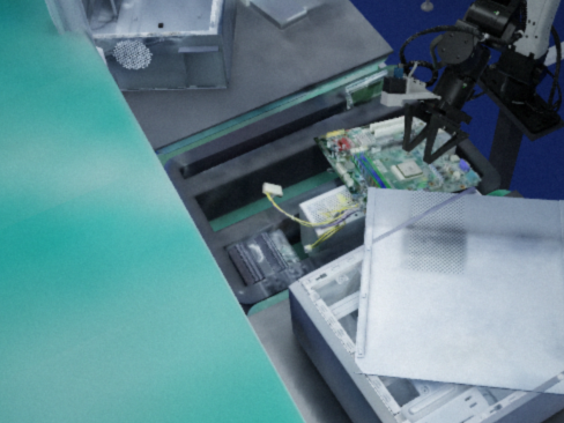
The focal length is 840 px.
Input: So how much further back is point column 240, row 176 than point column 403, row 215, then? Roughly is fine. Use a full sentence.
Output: Taking point column 403, row 215 as the reference, point column 240, row 176 is farther away by 1ft.
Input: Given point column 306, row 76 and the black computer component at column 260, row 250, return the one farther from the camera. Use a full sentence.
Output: Looking at point column 306, row 76 and the black computer component at column 260, row 250, the one further back is point column 306, row 76.
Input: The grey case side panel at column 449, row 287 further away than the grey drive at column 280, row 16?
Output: Nope.
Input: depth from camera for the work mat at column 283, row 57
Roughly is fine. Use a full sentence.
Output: The z-distance from the camera to the work mat at column 283, row 57 is 6ft.
